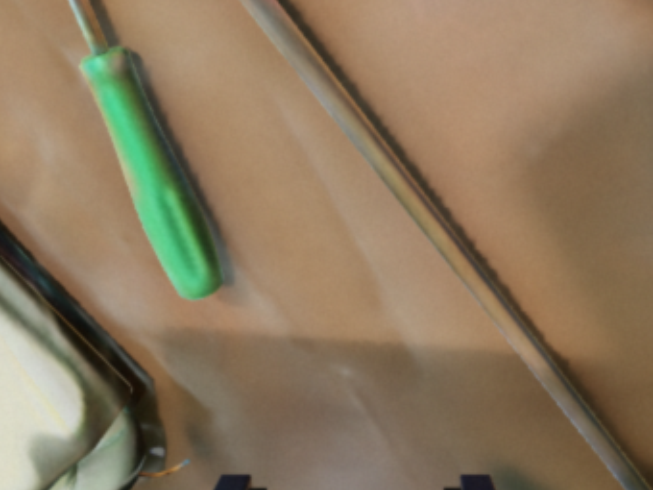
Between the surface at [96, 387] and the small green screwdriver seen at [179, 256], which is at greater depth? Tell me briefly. Looks like the surface at [96, 387].
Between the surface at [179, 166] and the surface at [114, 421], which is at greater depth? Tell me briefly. Looks like the surface at [114, 421].
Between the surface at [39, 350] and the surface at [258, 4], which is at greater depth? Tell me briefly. Looks like the surface at [39, 350].
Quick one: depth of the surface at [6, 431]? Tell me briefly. 14.8 centimetres from the camera.
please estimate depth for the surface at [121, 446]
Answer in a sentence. The camera is 15.6 centimetres from the surface at [121, 446].
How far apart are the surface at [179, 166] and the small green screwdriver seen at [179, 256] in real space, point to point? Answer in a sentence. It's about 1.5 centimetres.
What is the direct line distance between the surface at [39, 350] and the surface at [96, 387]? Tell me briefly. Around 1.3 centimetres.
